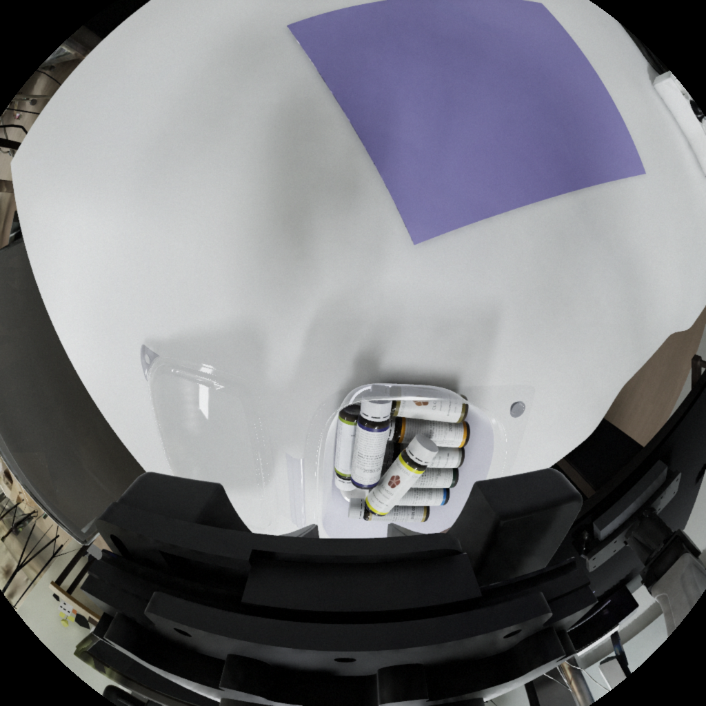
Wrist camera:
Q1. please estimate depth for pixel column 407, row 56
In cm, please. Round it.
A1. 16 cm from the camera.

Q2. Taking 10 cm as the threshold, is pixel column 167, row 294 beyond it from the camera? Return a boolean.
A2. true

Q3. quick q: the purple mat at column 505, row 125 under 7 cm from the cam? Return a boolean.
A3. false

Q4. Can you see whether the white bottle at column 375, row 444 or pixel column 564, row 558 is farther from the camera?
A4. It's pixel column 564, row 558.

